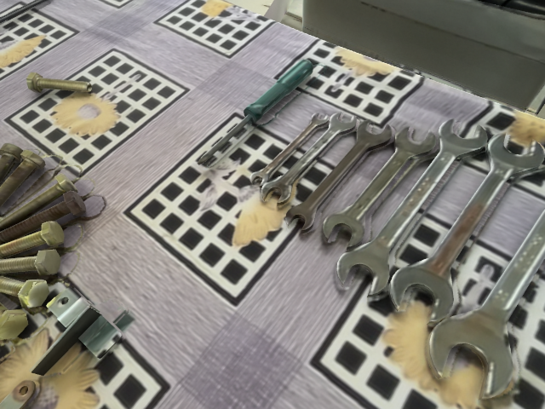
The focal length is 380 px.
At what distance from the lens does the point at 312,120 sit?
1.062 feet

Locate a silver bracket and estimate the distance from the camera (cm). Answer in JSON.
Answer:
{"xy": [95, 329], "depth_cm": 23.4}

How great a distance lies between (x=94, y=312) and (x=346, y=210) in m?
0.177

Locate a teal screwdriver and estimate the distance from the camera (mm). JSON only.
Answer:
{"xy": [273, 97], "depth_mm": 330}

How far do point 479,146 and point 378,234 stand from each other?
0.378 feet

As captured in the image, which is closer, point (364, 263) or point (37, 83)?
point (364, 263)

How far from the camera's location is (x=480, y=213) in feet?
0.843

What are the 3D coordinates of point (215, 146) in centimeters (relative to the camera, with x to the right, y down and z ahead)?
(-4.6, -4.7, 30.5)

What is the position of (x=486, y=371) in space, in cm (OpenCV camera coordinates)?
(11.5, 9.0, 20.2)

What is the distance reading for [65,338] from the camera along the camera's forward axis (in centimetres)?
22.2

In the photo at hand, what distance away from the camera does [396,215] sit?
261mm

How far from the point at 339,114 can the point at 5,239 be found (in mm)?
275

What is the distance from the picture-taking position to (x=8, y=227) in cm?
27.7

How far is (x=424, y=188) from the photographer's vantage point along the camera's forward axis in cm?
27.2

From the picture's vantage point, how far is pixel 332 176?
0.937ft

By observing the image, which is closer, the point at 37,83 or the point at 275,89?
the point at 275,89

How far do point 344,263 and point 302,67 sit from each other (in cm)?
19.5

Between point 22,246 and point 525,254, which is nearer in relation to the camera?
point 525,254

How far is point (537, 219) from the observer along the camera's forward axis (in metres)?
0.254
